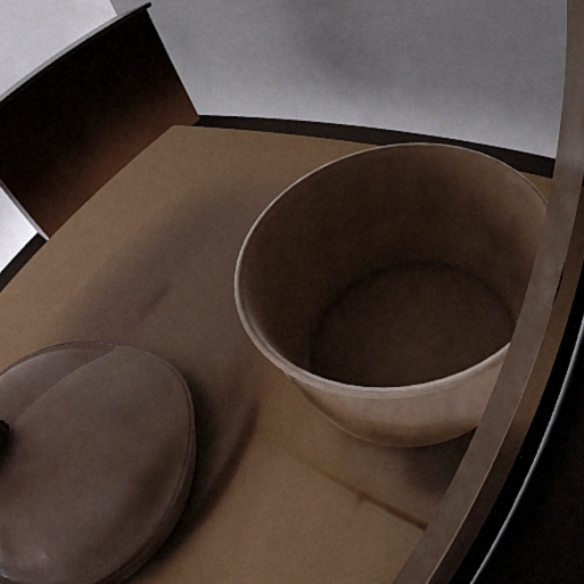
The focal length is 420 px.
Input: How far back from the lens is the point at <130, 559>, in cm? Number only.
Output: 41.8
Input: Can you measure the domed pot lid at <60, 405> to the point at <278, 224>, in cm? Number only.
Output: 40.5
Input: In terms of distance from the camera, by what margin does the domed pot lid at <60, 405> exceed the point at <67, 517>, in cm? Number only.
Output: 9.6
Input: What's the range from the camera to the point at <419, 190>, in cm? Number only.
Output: 51.0
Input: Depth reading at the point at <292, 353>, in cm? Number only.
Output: 50.3
